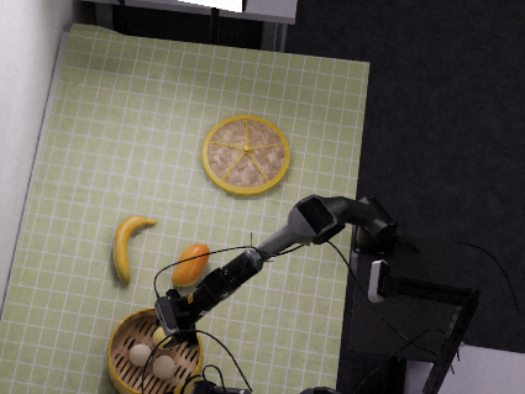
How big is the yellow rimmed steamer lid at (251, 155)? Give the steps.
Actual size ≈ 22.0 cm
Edges: (201, 155), (289, 155)
Size in pixels = 289 - 201 = 88 px
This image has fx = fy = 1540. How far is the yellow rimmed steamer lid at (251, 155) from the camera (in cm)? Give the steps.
Depth = focal length * actual size / size in pixels = 1540 * 22.0 / 88 = 385.0 cm
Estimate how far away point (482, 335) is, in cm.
444.2
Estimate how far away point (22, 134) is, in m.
3.64
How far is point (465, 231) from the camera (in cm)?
459.3
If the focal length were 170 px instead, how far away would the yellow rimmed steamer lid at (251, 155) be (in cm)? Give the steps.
Depth = focal length * actual size / size in pixels = 170 * 22.0 / 88 = 42.5 cm
